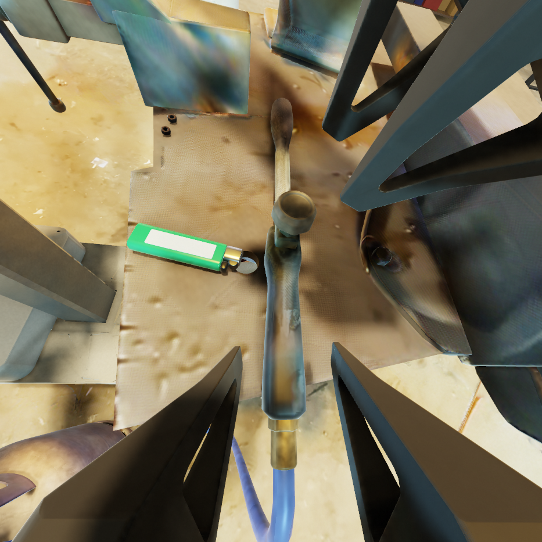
> From the camera's point of view, is the gas torch at (276, 387) more than 7.5 inches away? (yes/no)
No
> From the camera's point of view, is the spot at (258, 383) more than 3 inches away? (yes/no)
Yes
> From the camera's point of view, is the green lighter at (186, 252) more than 5 inches away? (yes/no)
Yes
> From the camera's point of view, is the spot at (271, 347) more than 8 inches away? (yes/no)
No
> From the camera's point of view, is the spot at (477, 344) more than 3 inches away? (yes/no)
Yes
> From the camera's point of view, is the spot at (335, 129) more than 10 inches away? (yes/no)
No
> I want to know how far the spot at (186, 260) is from the camera. Report lengths in inches. Number only.
6.7
> Find the distance between the blue gas hose at (278, 539) and the camera. Report lengths in inches. Number only.
4.2
